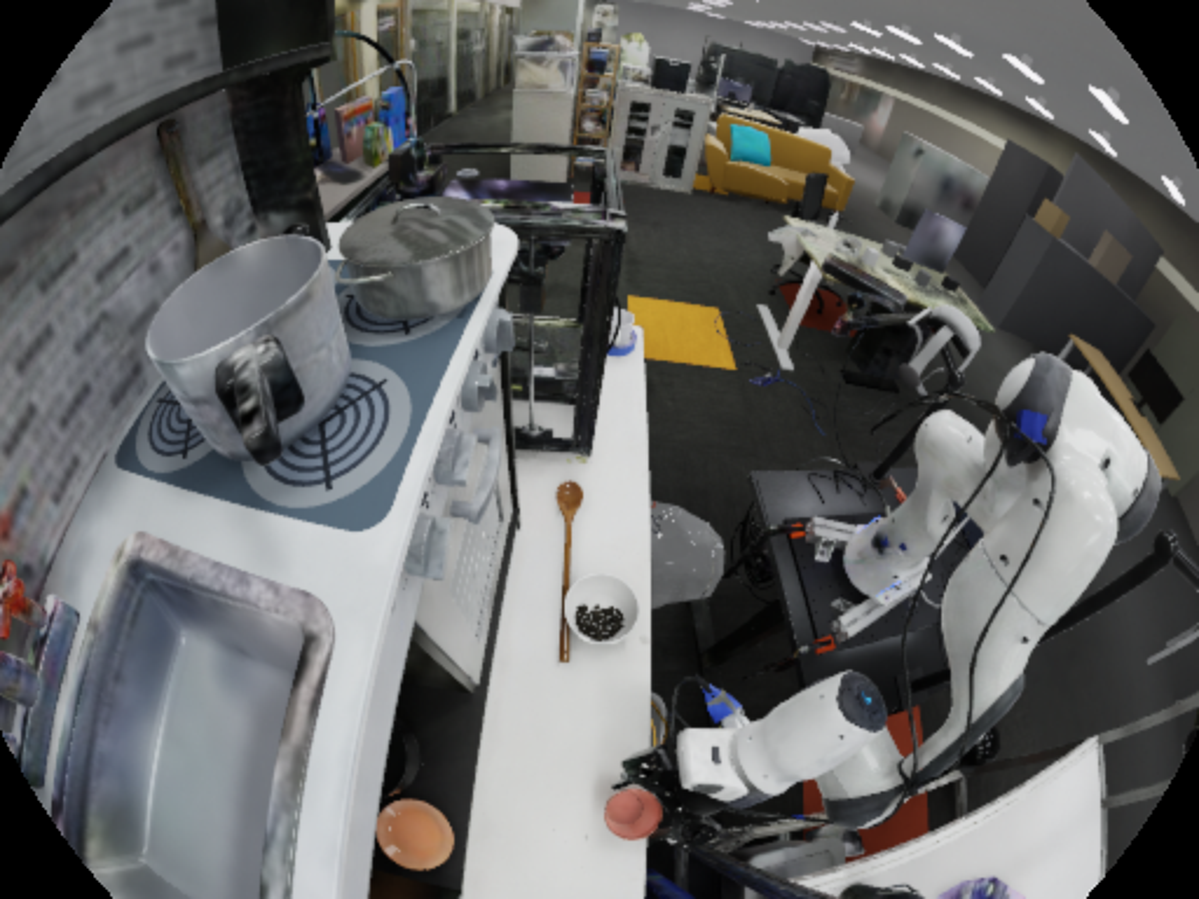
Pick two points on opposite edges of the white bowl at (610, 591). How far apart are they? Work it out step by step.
Real size: about 11.7 cm
Edges: (564, 608), (639, 608)
Apparent size = 639 - 564 = 75 px
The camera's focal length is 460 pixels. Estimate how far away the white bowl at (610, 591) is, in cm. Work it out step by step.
Distance = focal length * real size / apparent size = 460 * 11.7 / 75 = 71.8 cm
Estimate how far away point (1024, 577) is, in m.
0.229
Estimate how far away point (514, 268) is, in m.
0.598
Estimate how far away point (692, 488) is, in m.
1.950
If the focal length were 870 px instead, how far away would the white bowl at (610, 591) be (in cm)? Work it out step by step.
Distance = focal length * real size / apparent size = 870 * 11.7 / 75 = 135.7 cm
